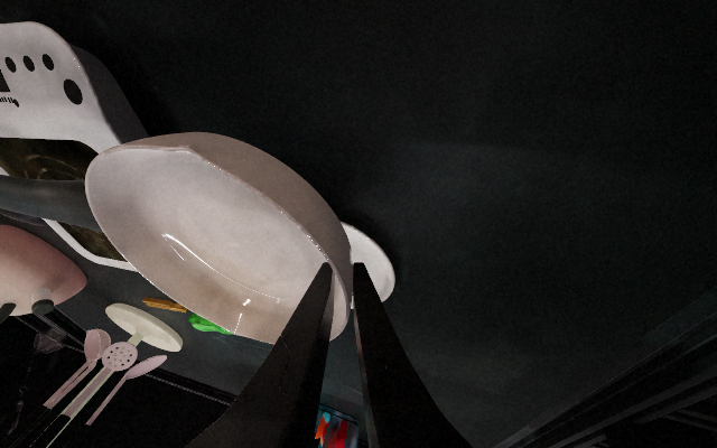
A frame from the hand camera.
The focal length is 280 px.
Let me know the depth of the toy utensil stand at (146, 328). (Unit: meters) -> Approximately 0.447 meters.
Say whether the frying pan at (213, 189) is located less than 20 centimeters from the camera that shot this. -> yep
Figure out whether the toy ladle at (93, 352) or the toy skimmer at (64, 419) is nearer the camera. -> The toy skimmer is in front.
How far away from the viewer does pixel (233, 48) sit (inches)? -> 5.3 inches or so.
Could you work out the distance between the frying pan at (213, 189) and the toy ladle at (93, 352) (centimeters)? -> They're about 48.1 centimeters apart.
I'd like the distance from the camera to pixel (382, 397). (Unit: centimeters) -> Pixel (382, 397) sits about 6.9 centimeters away.
